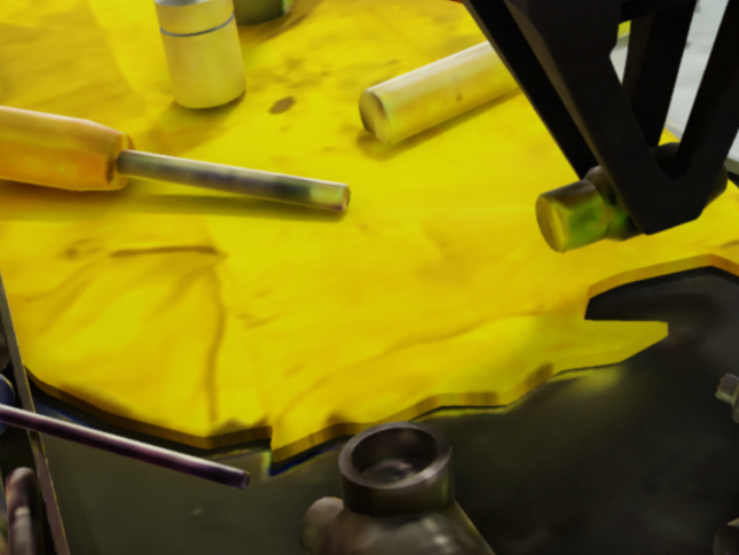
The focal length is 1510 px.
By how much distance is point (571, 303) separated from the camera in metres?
0.351

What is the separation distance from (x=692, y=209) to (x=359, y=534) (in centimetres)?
11.6

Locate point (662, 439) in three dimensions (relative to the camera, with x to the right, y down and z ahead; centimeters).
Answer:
(6.1, 3.4, 31.4)

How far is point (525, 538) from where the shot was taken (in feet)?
0.971

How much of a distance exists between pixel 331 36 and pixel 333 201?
10.6cm

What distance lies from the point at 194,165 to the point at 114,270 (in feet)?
0.127

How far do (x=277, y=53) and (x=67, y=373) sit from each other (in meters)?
0.161

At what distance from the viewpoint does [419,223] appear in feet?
1.274

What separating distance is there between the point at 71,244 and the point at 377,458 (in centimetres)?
14.7

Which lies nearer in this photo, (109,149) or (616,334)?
(616,334)

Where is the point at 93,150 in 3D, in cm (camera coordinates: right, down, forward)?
(-7.5, -3.4, 41.4)

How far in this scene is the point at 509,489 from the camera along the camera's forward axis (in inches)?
12.14

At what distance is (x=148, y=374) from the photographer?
35.1 centimetres

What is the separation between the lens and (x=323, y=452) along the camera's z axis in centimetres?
32.7

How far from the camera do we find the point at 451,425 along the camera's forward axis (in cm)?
32.8

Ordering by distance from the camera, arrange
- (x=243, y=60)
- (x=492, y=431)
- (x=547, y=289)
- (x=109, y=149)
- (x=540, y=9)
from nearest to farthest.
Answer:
1. (x=540, y=9)
2. (x=492, y=431)
3. (x=547, y=289)
4. (x=109, y=149)
5. (x=243, y=60)

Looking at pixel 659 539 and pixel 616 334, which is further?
pixel 616 334

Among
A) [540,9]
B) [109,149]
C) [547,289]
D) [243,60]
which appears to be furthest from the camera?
[243,60]

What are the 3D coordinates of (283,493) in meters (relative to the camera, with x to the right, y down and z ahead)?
(-0.018, 0.045, 0.318)

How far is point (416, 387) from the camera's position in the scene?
33.4 cm

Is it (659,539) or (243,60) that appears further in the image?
(243,60)

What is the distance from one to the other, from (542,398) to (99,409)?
0.100 m

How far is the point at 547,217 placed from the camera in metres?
0.344
